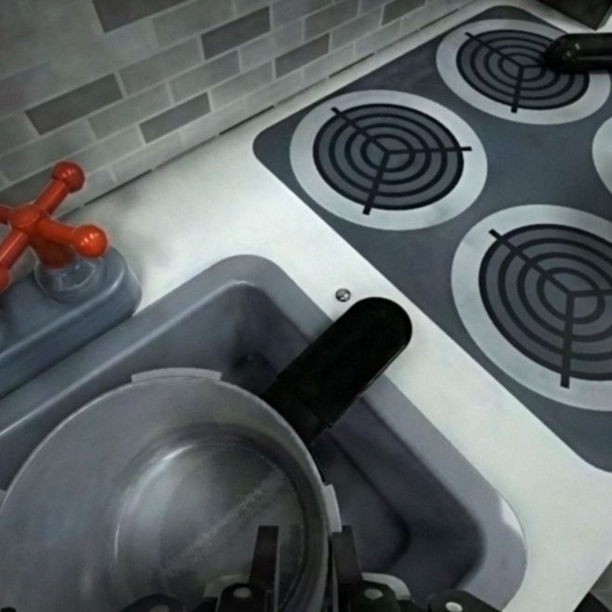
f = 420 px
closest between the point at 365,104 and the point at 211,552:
the point at 211,552
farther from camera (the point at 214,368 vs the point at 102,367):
the point at 214,368
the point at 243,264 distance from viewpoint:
21.3 centimetres
